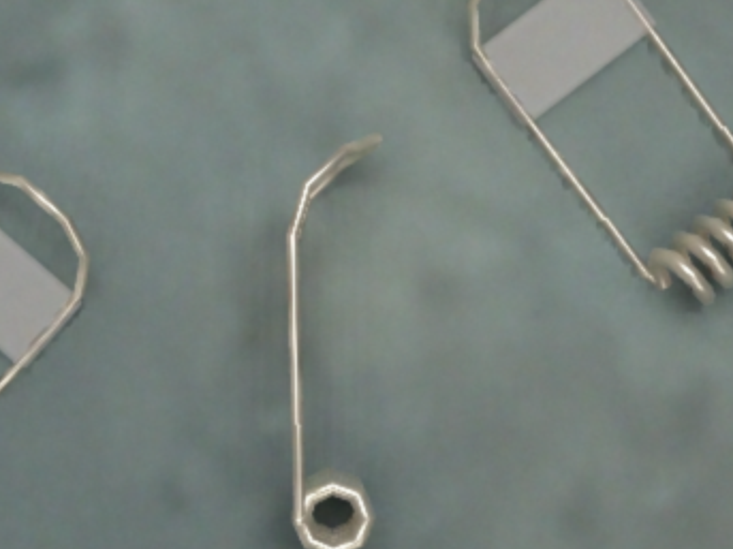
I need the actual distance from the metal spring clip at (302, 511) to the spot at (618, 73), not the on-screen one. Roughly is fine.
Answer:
6 cm
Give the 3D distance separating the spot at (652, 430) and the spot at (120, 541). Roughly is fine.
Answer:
5 cm
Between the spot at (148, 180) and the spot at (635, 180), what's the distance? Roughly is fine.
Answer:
5 cm
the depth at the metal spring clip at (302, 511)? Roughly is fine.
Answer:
15 cm
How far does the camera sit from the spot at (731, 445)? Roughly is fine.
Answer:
17 cm
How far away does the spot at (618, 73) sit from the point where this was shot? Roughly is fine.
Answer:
17 cm
